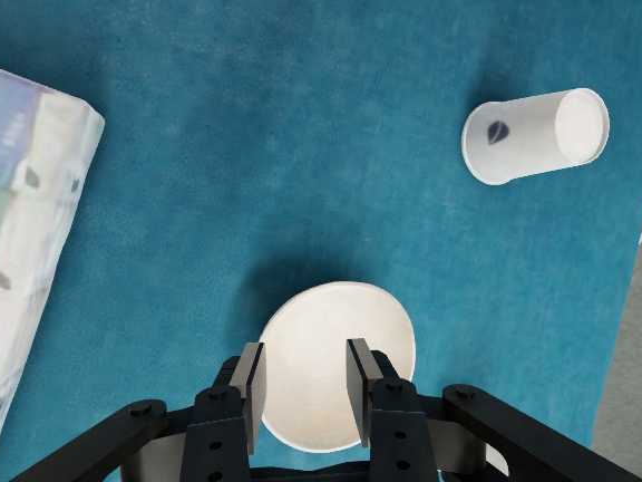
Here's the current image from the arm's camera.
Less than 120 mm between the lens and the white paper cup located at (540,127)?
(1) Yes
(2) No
(2) No
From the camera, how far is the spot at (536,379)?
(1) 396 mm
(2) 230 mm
(1) 396 mm
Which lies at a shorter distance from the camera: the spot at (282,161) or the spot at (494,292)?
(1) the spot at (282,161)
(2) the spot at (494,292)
(1) the spot at (282,161)
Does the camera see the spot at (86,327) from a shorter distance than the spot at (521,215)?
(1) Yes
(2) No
(1) Yes
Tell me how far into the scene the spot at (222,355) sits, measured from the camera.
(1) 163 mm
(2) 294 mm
(2) 294 mm
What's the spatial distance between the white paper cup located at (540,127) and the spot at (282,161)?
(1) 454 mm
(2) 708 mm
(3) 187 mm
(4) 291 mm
(3) 187 mm
